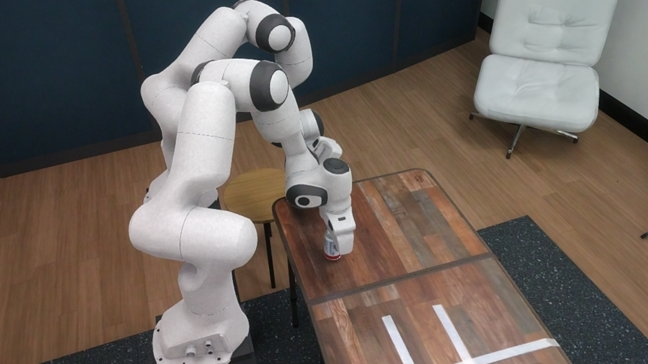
The depth at the chair near [536, 84] is 2.87 metres.
When the spot at [540, 265] and the spot at [178, 35] are compared by distance to the camera, the closer is the spot at [540, 265].
Taking depth into account, the spot at [178, 35] and the spot at [540, 265] are 2.27 metres apart.
